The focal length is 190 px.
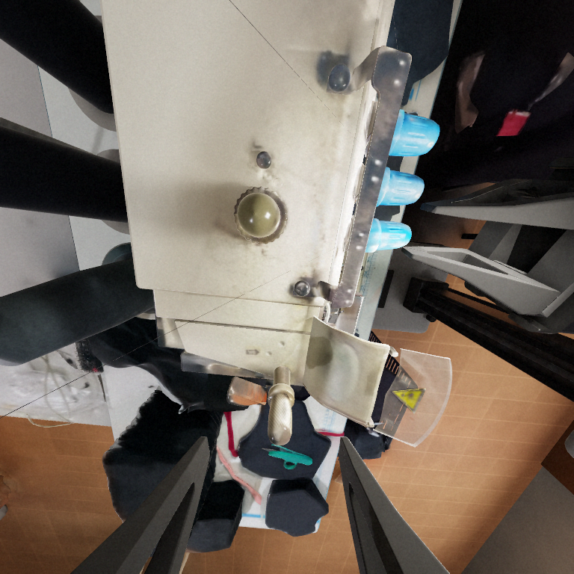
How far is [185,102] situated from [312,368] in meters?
0.16

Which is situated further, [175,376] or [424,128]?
[175,376]

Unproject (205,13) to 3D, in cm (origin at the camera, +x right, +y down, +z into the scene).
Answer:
(-3.5, -11.6, 8.0)

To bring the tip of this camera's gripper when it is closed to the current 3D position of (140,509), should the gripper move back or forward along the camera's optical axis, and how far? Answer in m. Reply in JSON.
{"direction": "back", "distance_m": 0.035}

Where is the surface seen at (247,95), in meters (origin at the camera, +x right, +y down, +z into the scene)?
(-0.019, -0.090, 0.088)

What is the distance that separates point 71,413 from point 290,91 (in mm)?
702

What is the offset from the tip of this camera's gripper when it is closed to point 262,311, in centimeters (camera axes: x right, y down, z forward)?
(-0.9, -6.2, 2.8)

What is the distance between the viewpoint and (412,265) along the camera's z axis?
900mm

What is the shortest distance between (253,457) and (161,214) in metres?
0.56

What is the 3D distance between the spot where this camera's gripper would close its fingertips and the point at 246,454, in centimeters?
47.6

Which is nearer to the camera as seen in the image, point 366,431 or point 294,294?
point 294,294

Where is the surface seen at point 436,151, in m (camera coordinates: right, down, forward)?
(0.410, -0.371, 0.512)

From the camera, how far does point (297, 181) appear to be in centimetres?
9.8

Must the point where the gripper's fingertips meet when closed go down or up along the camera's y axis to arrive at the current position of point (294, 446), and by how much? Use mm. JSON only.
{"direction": "down", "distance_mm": 289}

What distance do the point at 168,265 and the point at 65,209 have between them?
14.2 cm

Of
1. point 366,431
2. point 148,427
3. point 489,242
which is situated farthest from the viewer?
point 366,431

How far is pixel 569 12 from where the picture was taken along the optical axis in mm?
380

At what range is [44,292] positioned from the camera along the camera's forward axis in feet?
0.50

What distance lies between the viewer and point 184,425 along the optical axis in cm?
32.9

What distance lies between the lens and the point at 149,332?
303mm

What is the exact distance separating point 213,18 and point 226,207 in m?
0.07

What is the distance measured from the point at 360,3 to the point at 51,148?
0.22m

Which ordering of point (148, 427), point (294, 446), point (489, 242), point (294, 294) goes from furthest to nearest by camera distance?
point (294, 446)
point (148, 427)
point (489, 242)
point (294, 294)

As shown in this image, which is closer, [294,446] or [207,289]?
[207,289]

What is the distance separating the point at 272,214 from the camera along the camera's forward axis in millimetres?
83

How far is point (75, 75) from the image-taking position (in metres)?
0.16

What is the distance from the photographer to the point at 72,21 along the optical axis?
0.14 meters
